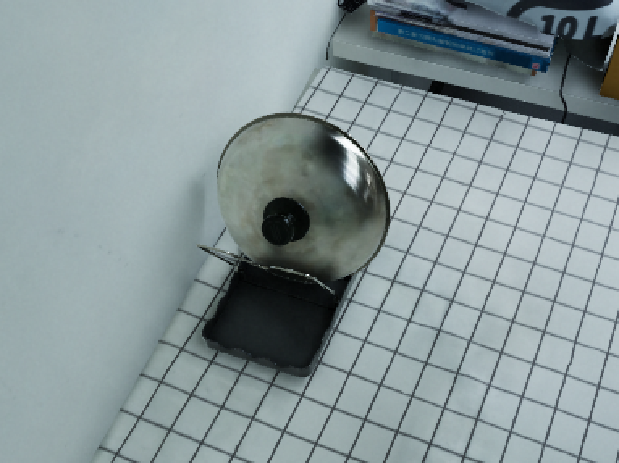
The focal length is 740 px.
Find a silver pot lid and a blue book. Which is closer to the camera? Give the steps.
Silver pot lid: pixel (336, 228), depth ≈ 82.3 cm
Blue book: pixel (437, 36), depth ≈ 110.6 cm
Compare the depths: 82.3 < 110.6
Closer to the camera: silver pot lid
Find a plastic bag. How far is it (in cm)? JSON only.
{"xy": [584, 12], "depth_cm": 104.3}
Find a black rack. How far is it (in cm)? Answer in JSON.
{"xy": [265, 300], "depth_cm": 91.1}
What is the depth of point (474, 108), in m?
1.09
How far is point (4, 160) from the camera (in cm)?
54.1
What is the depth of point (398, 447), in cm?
81.5
